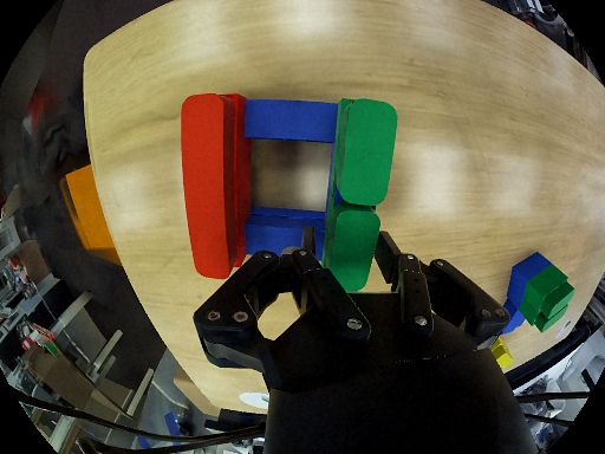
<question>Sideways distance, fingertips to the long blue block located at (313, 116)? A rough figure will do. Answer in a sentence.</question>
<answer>Measured left/right from the fingertips, the long blue block located at (313, 116) sits 1 in to the left.</answer>
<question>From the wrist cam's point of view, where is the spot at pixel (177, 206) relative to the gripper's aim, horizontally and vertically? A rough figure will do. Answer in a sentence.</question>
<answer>To face the spot at pixel (177, 206) head-on, the hand should translate 7 in to the left and 0 in up.</answer>
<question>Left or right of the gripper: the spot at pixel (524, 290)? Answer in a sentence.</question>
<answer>Compared with the jaws, the spot at pixel (524, 290) is off to the right.</answer>
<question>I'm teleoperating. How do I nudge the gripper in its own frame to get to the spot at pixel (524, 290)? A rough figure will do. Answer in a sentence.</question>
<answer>Measured from the fingertips in the gripper's frame, the spot at pixel (524, 290) lies 11 in to the right, 3 in down and 1 in forward.</answer>
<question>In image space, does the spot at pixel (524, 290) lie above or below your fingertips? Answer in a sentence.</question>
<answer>In the photo, the spot at pixel (524, 290) is below the fingertips.</answer>
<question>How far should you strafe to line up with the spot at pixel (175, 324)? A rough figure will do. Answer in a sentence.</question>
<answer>The arm's lateral step to align the jaws with the spot at pixel (175, 324) is 9 in to the left.</answer>
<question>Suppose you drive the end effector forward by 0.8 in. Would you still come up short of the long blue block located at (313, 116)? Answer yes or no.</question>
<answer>no</answer>
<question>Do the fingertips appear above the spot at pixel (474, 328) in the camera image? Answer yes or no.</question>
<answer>Yes.</answer>
